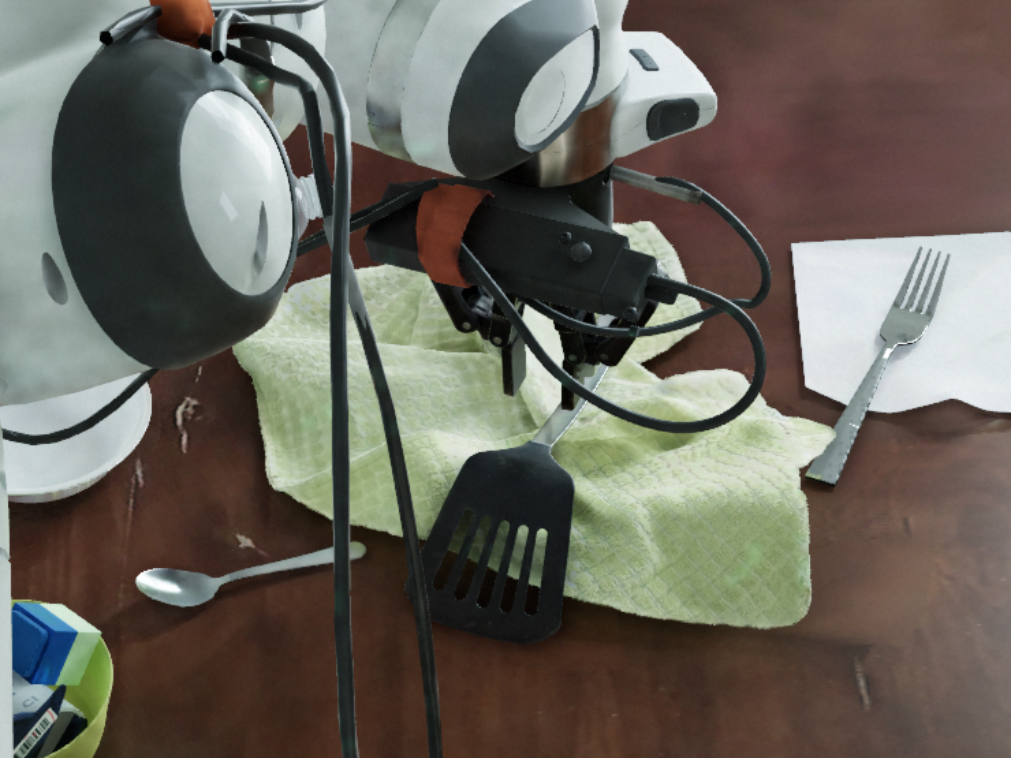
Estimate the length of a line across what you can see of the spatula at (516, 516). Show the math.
Actual size ≈ 7.3 cm
Opposite edges: (441, 508), (571, 523)
Size in pixels = √((571 − 441)² + (523 − 508)²) = 131 px
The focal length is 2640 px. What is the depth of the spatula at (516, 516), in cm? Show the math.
Depth = focal length × actual size ÷ size in pixels = 2640 × 7.3 ÷ 131 = 147.1 cm
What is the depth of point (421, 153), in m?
1.230
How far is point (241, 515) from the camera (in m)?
1.528
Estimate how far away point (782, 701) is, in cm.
139.8
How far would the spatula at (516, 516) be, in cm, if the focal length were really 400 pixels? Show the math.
Depth = focal length × actual size ÷ size in pixels = 400 × 7.3 ÷ 131 = 22.3 cm
